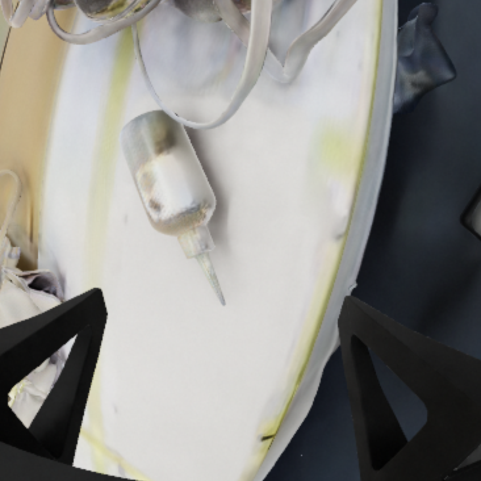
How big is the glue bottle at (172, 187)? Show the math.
Actual size ≈ 10.5 cm
Opposite edges: (142, 114), (190, 229)
Size in pixels = √((190 - 142)² + (229 - 114)²) = 125 px
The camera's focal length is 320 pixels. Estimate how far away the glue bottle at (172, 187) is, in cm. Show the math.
Depth = focal length × actual size / size in pixels = 320 × 10.5 / 125 = 26.9 cm
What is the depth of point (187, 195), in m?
0.247
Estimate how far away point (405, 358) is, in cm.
6.5
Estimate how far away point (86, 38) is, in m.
0.203
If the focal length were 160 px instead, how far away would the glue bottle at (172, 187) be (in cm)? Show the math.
Depth = focal length × actual size / size in pixels = 160 × 10.5 / 125 = 13.4 cm
